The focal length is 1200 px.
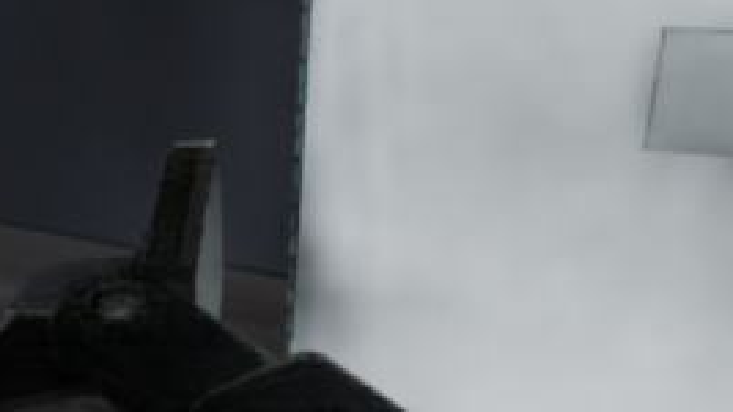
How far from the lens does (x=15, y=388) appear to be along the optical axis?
10.8 cm

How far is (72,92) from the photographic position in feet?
0.709

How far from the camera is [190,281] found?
0.395 ft

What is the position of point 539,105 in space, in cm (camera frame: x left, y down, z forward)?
(-1.9, -1.1, 13.1)

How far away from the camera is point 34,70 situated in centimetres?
21.4

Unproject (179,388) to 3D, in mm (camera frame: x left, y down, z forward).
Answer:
(15, 15, 98)

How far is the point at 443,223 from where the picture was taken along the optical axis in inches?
5.32

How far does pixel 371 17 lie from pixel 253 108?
9.4 cm

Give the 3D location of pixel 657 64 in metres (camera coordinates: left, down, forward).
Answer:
(-0.031, -0.015, 0.129)

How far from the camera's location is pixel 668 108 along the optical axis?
0.130 meters

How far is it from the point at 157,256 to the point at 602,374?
0.055m

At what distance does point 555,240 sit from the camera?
0.448 ft

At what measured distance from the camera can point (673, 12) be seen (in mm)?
128

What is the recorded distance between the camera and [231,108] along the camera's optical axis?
21.9cm

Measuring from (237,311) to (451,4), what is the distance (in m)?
1.053
